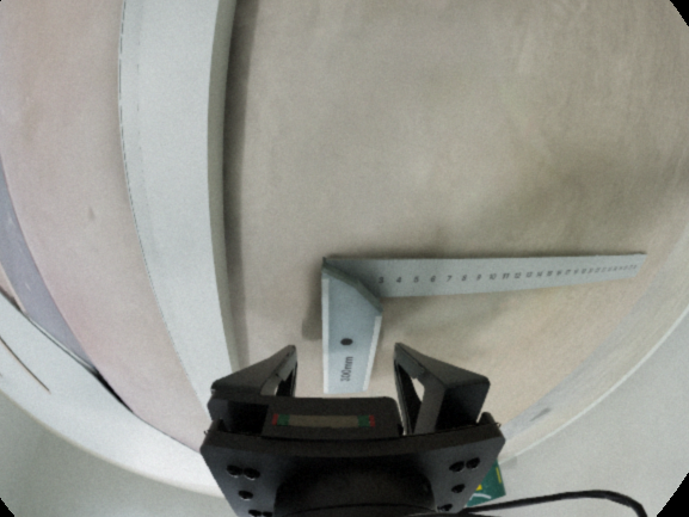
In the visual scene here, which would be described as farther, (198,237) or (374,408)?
(198,237)

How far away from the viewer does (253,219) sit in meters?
0.13

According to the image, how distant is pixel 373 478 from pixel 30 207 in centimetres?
24.9

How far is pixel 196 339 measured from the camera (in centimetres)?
16.0

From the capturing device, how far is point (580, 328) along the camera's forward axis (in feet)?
0.73

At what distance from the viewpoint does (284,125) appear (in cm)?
10.6

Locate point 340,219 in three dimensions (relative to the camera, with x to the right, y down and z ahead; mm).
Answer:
(-2, -19, 134)

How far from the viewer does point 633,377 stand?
0.54 metres

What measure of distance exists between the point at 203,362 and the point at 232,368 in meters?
0.02

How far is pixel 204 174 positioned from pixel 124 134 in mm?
42

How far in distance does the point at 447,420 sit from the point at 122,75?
0.623 ft

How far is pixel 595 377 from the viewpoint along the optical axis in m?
0.48

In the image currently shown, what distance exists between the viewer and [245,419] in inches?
3.60

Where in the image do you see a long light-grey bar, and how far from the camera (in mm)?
(183,242), 116 mm

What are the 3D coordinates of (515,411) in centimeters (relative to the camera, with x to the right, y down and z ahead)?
(26.8, 24.0, 35.2)

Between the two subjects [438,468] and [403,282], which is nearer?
[438,468]

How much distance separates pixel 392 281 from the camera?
15.6 cm

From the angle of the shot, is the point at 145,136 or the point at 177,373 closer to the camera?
the point at 145,136
